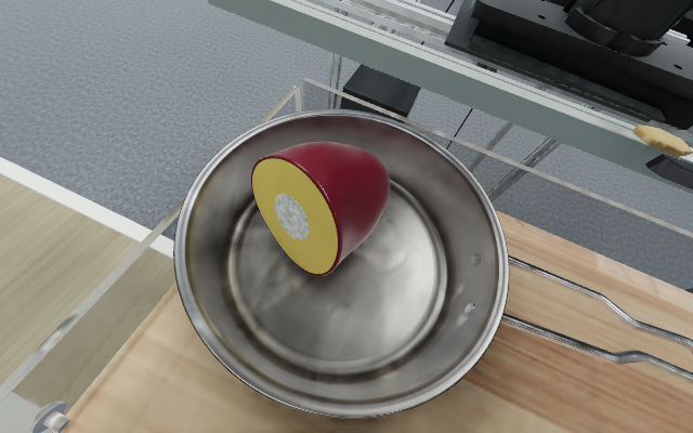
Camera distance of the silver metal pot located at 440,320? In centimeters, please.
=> Maybe 9.0 cm.
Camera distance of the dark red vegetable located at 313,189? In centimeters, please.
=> Maybe 6.7 cm.
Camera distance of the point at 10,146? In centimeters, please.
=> Maybe 75.4 cm.
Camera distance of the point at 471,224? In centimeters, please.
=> Maybe 9.3 cm.
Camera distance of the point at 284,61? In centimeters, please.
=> Maybe 117.8 cm.
